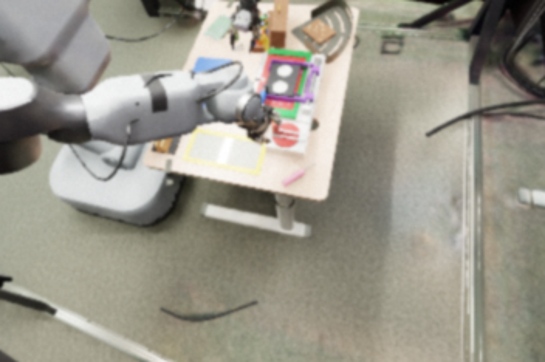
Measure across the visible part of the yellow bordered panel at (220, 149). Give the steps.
Actual size ≈ 25.7 cm
Opposite edges: (188, 143), (264, 158)
Apparent size = √((264 - 188)² + (158 - 143)²) = 77 px
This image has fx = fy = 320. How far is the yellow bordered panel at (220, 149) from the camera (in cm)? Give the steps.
Distance = focal length · actual size / apparent size = 320 · 25.7 / 77 = 106.8 cm
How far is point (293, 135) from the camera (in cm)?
94.0
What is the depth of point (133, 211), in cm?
134.4
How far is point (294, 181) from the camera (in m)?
0.927
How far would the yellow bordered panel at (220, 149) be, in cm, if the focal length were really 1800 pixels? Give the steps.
Distance = focal length · actual size / apparent size = 1800 · 25.7 / 77 = 600.8 cm
